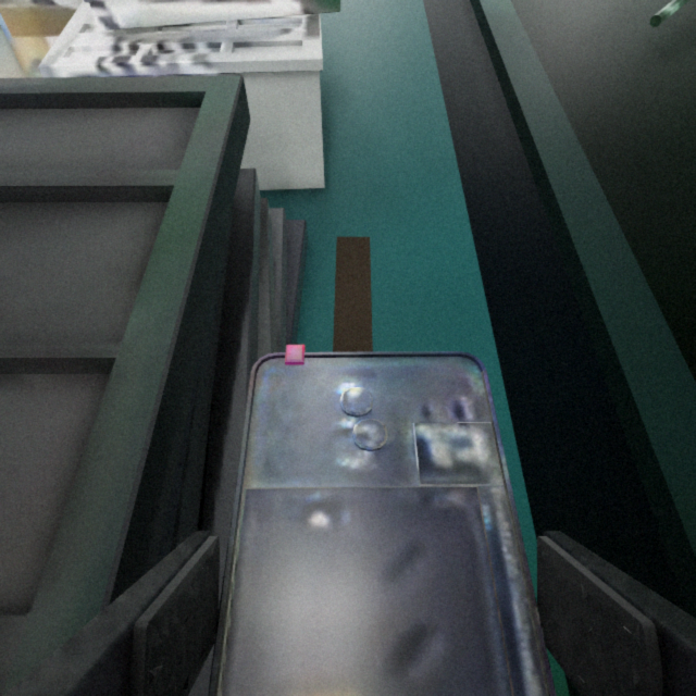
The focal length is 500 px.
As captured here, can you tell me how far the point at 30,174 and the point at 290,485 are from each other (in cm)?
25.1

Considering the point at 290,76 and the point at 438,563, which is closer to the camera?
the point at 438,563

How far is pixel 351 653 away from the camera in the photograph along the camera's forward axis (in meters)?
0.112

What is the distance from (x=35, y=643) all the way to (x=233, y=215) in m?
0.332

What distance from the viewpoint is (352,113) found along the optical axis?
0.769 meters

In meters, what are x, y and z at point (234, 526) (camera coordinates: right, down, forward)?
(-0.029, 0.046, 0.128)

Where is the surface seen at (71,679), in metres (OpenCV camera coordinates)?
(-0.034, 0.041, 0.062)

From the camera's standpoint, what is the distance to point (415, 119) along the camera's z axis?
29.87 inches

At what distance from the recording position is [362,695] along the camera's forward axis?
107 mm

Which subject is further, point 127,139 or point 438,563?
point 127,139

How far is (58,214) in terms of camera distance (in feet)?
0.889

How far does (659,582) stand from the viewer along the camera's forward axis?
0.368 metres

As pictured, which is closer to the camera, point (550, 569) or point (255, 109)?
point (550, 569)

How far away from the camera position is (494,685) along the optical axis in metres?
0.108

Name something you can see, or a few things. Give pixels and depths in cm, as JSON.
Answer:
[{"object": "black tray", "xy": [268, 298], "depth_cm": 40.2}]

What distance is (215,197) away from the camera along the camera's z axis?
0.271 metres

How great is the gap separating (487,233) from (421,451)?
0.511 meters

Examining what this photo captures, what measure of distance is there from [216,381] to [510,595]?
233 millimetres
